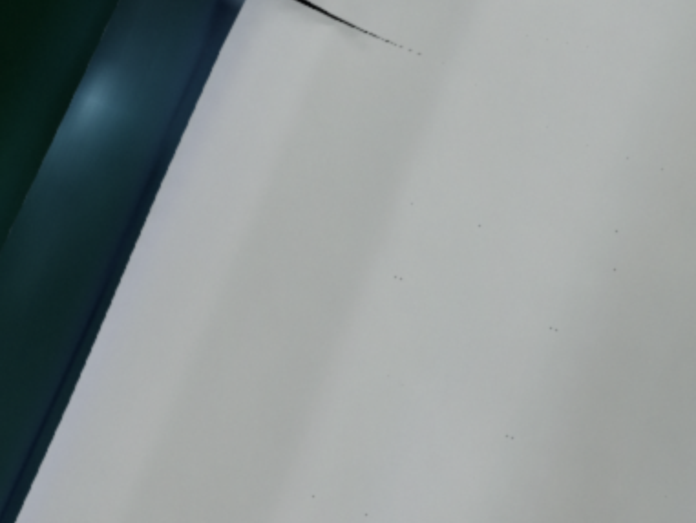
[INFO] distance from point (221, 489) to point (28, 116) (centimeters): 11
[INFO] camera-to-point (373, 8) distance (centimeters): 31
[INFO] viewer distance to point (28, 116) (centimeters): 32
[INFO] point (263, 282) distance to camera (centimeters): 30
